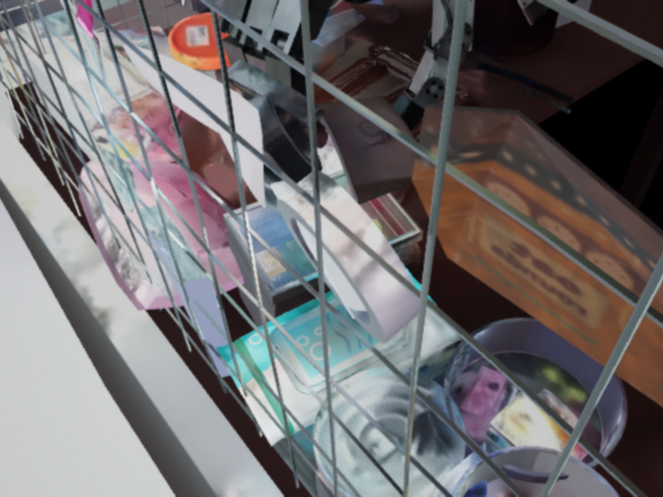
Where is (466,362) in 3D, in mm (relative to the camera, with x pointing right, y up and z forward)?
(102, -87, 514)

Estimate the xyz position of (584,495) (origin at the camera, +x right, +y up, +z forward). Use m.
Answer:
(0.157, -0.154, 0.421)

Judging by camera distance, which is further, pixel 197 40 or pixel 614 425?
pixel 197 40

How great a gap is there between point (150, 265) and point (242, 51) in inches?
8.60

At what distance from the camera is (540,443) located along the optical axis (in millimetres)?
467

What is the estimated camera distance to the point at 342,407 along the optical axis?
0.47 m

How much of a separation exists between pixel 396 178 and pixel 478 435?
0.20 meters

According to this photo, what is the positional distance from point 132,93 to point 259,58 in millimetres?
322

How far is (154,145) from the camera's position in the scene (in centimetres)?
77.3

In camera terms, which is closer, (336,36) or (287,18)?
(287,18)

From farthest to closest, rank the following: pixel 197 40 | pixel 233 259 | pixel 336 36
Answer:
pixel 336 36
pixel 197 40
pixel 233 259

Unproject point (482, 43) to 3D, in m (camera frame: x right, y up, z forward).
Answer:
(0.215, 0.292, 0.962)

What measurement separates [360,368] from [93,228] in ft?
1.08

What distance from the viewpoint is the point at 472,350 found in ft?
1.66

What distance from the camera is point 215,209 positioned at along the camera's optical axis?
674 mm

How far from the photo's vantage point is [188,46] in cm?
76.2

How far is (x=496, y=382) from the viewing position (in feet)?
1.64

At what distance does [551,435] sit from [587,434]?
0.03m

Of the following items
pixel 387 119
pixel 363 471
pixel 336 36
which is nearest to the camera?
pixel 363 471

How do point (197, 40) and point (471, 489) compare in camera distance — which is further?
point (197, 40)

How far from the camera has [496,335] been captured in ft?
1.67

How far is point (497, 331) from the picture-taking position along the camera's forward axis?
0.51 metres

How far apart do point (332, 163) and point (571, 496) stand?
0.49m
